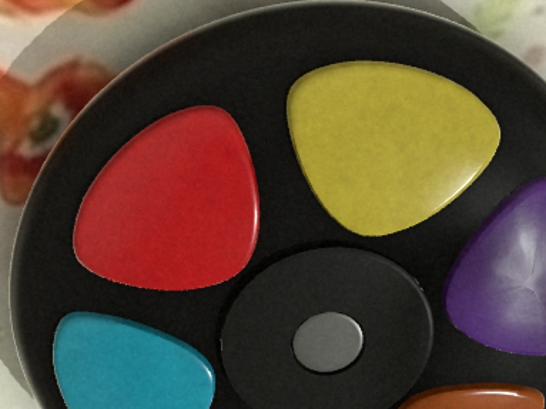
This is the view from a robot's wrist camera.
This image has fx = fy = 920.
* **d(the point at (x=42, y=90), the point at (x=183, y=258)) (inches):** 2
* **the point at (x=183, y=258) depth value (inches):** 9
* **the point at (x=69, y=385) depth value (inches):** 9
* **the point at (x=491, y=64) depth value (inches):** 8
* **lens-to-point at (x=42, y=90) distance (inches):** 9
